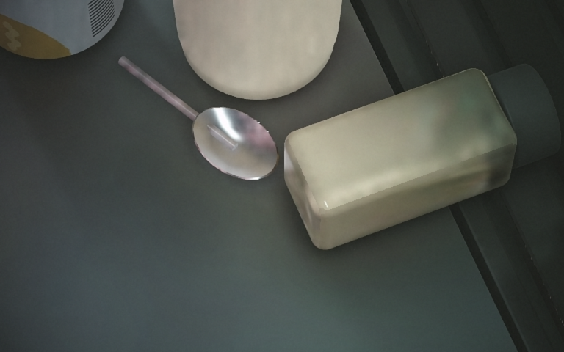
| the spot at (382, 244) depth value | 92 centimeters. |
| the spot at (498, 202) depth from viewpoint | 94 centimeters. |
| the rectangular bottle near (438, 149) z-depth | 89 centimeters. |
| the steel spoon near (242, 138) ↔ the spot at (159, 295) distance | 8 centimeters. |
